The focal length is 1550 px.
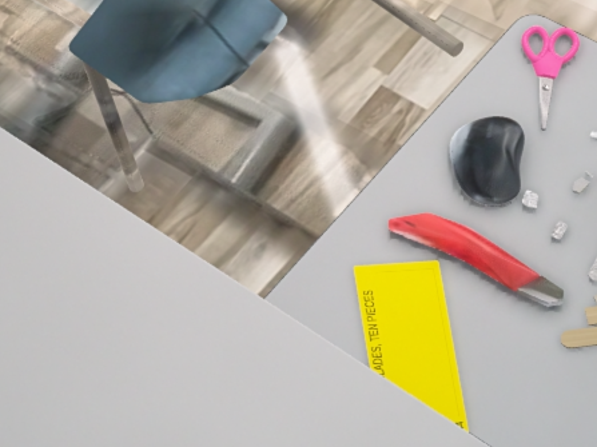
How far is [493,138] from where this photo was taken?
1.589 m

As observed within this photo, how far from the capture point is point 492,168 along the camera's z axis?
1577mm

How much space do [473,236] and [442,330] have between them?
105mm

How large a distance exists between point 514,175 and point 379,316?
0.204 meters

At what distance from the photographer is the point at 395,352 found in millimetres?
1503

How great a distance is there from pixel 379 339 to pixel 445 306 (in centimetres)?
7.3

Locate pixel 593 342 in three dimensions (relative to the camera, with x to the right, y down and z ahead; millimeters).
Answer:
(279, 112, 1481)

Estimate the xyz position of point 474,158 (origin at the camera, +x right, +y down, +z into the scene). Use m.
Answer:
(0.180, -0.067, 1.586)

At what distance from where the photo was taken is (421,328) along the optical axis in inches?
59.60

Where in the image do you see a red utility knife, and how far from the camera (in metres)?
[540,286], 1.511 metres

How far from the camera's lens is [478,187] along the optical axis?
1578 millimetres

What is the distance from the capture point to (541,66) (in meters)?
1.666

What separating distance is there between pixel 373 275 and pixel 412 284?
41 millimetres

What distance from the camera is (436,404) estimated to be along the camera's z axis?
4.812ft

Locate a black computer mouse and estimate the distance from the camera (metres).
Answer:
[476, 171], 1.581 metres

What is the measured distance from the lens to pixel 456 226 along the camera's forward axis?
1562 mm
